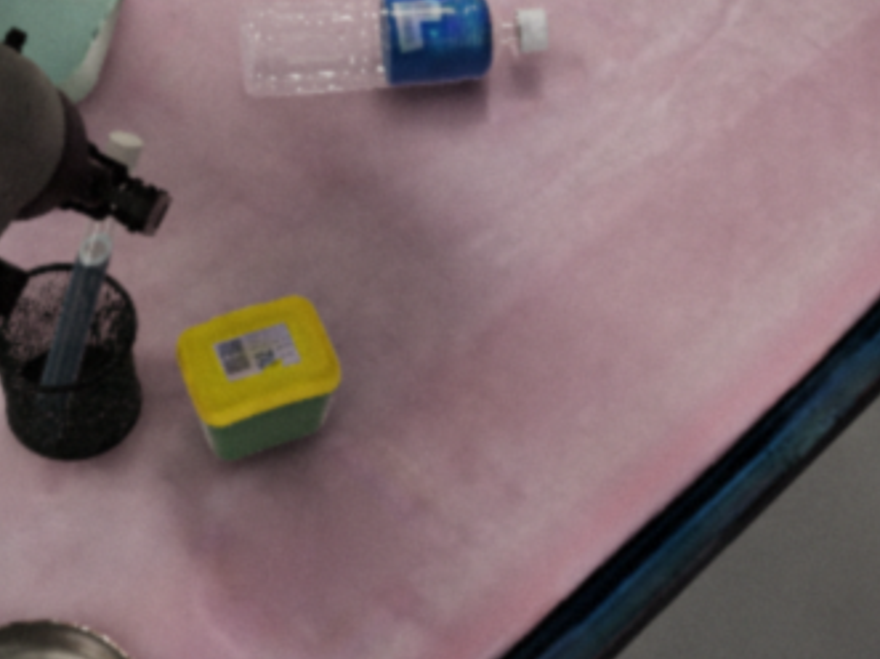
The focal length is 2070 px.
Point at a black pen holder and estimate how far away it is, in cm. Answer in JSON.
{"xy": [89, 426], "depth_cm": 124.2}
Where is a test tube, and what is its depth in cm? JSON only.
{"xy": [70, 338], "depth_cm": 123.2}
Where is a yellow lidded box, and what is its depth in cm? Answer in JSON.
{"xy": [309, 413], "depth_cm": 126.0}
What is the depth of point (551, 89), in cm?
146.4
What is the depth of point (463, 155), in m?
1.425
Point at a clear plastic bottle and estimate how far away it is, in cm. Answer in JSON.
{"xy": [293, 57], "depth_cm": 139.4}
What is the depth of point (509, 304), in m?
1.362
